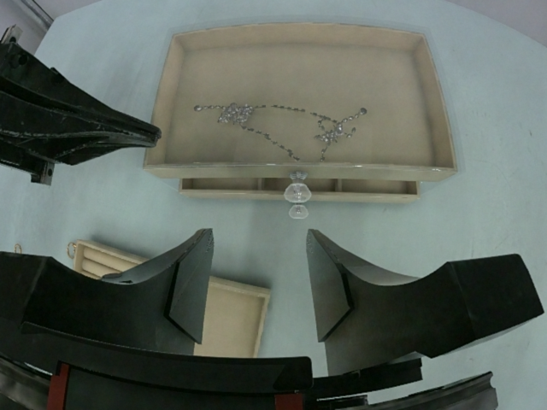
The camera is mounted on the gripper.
1. the surface at [275, 342] vs the beige jewelry box at [283, 114], which is further away
A) the beige jewelry box at [283, 114]
B) the surface at [275, 342]
B)
2. Are the camera and the beige container at [292, 193] separated by more than 120 millimeters?
A) No
B) Yes
B)
3. How far apart are the beige container at [292, 193] and the beige jewelry box at [283, 114] in real space, point to point?
A) 36 millimeters
B) 76 millimeters
C) 52 millimeters
D) 111 millimeters
C)
4. The surface at [185, 304] is how far from the camera?
A) 94 millimeters
B) 182 millimeters
A)
5. What's the range from the camera to the surface at [528, 144]?
A) 141 millimeters
B) 458 millimeters
C) 254 millimeters
D) 826 millimeters
C)
